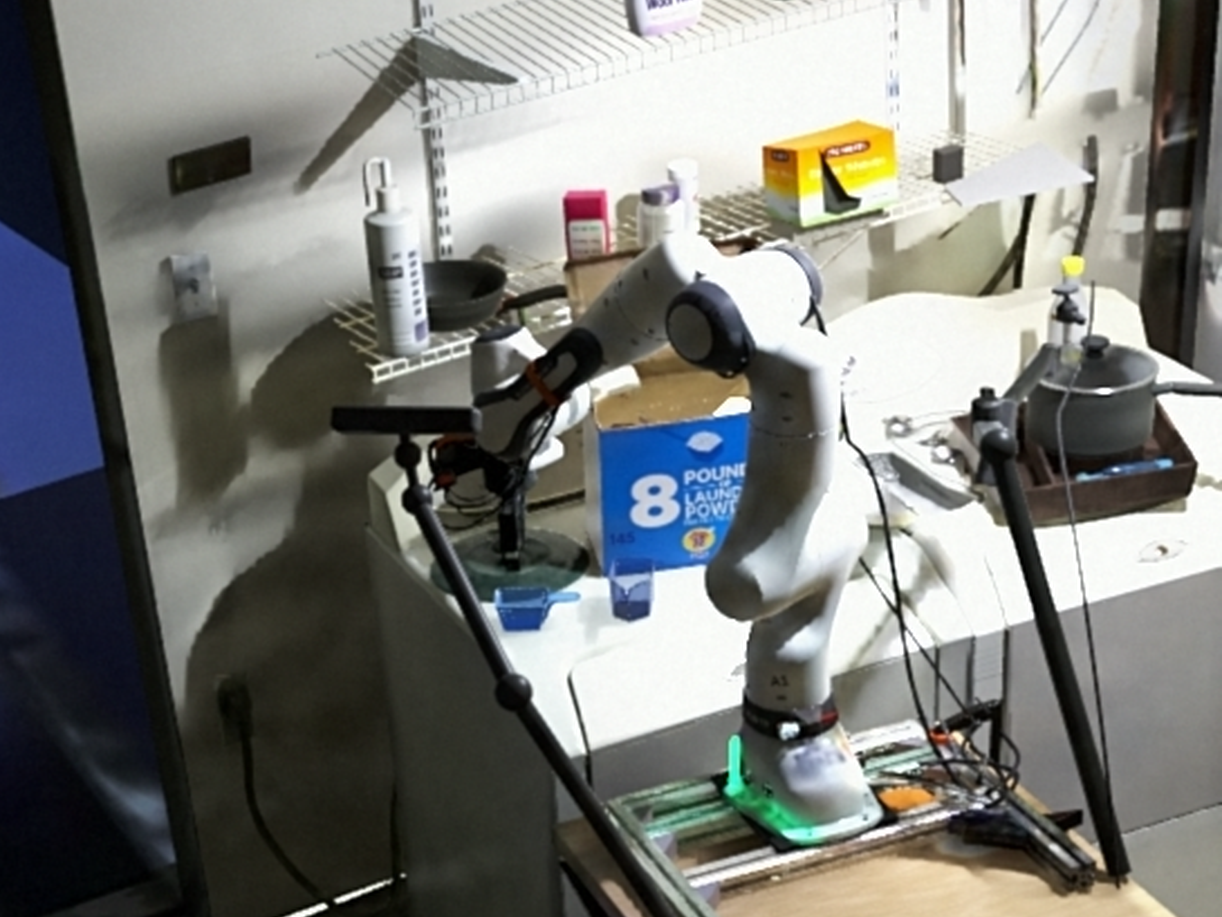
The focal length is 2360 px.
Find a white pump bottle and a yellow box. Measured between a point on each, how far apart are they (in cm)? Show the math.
White pump bottle: at (393, 256), depth ≈ 349.4 cm
Yellow box: at (835, 160), depth ≈ 376.4 cm
Difference across the image ≈ 74.0 cm
Depth difference = 376.4 - 349.4 = 27.0 cm
Distance = √(difference across the image² + depth difference²) = √(74.0² + 27.0²) = 78.8 cm
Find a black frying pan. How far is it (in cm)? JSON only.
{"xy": [465, 303], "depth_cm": 359.7}
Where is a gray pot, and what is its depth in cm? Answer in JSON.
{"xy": [1084, 436], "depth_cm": 357.8}
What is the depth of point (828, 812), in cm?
304.1
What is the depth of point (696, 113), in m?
3.990
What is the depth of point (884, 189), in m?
3.808
